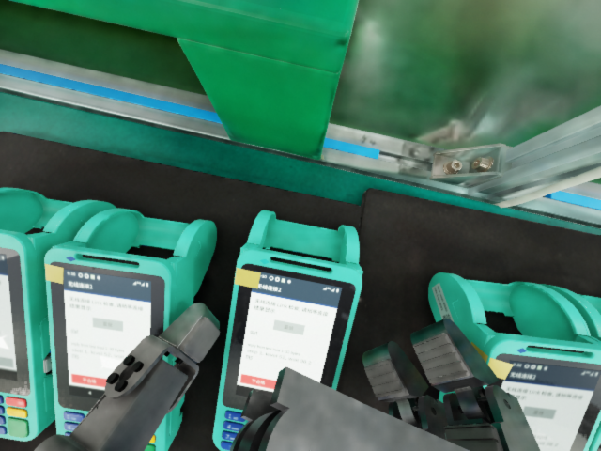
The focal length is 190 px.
**Quick one: how much further out is the spot at pixel (463, 253) than the spot at pixel (106, 412)? [metres]**
0.093 m

**Is the spot at pixel (345, 133) or the spot at pixel (15, 278) the nearer one?**
the spot at pixel (15, 278)

**Checking: how far is the spot at pixel (107, 236) from my camera right now? [metres]**
0.145 m

**Using depth, how far is the spot at pixel (107, 236) from the spot at pixel (347, 370)? [metres]**
0.215 m

